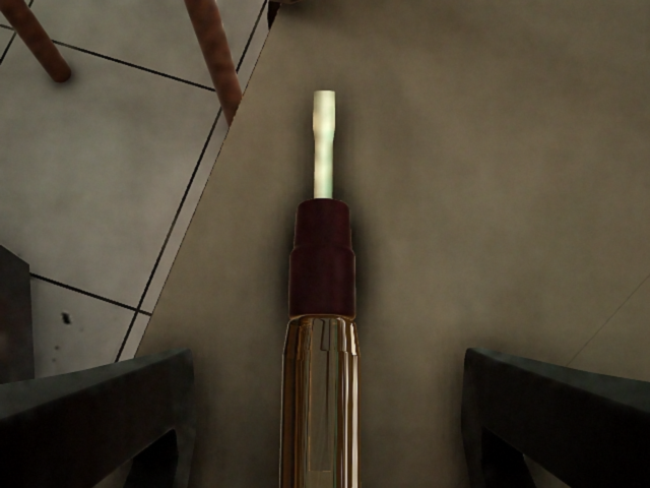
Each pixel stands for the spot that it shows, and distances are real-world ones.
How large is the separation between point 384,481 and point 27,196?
89.6cm

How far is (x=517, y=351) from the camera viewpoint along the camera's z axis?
0.423 ft

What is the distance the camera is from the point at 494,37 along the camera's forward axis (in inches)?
5.76

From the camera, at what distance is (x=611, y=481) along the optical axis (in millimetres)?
62

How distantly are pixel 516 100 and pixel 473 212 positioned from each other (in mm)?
25

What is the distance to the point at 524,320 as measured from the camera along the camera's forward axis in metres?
0.130

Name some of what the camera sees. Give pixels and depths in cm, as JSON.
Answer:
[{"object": "stool", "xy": [229, 93], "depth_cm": 82.5}, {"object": "amber handled screwdriver", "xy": [326, 354], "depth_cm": 11.7}]

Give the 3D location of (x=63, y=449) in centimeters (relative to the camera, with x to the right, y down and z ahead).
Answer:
(-2.2, 1.8, 6.4)

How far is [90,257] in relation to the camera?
0.906m

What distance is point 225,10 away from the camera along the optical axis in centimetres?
100.5

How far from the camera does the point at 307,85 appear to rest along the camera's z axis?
0.143 meters

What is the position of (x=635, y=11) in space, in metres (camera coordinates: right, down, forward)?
(0.061, -0.046, 0.148)

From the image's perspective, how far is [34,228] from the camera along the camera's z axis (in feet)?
3.007

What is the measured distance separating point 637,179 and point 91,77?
3.069 ft

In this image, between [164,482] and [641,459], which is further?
[164,482]

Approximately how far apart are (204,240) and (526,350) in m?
0.060

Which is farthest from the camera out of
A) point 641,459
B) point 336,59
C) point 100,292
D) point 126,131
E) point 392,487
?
point 126,131

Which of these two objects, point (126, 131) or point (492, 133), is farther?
point (126, 131)
